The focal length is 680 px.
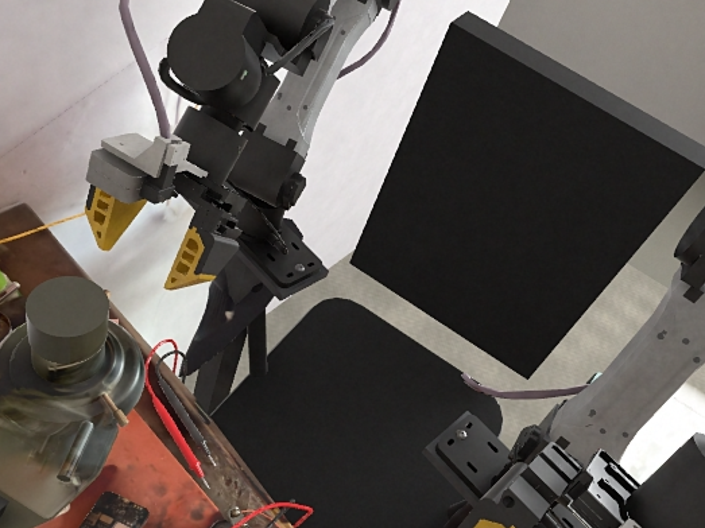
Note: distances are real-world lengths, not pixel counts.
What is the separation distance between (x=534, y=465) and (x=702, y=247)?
0.810ft

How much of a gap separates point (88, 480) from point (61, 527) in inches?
6.64

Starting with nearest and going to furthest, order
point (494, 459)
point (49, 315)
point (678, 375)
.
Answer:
point (49, 315), point (678, 375), point (494, 459)

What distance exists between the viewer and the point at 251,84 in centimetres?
52.5

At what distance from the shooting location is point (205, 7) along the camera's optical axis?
19.35 inches

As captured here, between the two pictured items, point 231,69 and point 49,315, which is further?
point 231,69

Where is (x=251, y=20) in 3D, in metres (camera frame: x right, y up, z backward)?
(-0.073, 0.176, -0.495)

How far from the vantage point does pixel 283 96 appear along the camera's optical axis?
77.4 cm

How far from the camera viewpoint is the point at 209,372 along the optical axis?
3.626 feet

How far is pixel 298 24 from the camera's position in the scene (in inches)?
21.99

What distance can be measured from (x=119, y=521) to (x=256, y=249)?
367 millimetres

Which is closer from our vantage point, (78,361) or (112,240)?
(78,361)

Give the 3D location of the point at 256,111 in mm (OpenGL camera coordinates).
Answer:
(-80, 129, -577)

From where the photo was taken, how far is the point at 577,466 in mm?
360

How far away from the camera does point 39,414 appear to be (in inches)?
18.14

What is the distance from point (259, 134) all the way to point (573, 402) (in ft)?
1.440

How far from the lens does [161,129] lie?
1.610 ft

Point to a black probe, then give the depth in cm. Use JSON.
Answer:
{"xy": [175, 407], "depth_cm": 69.9}
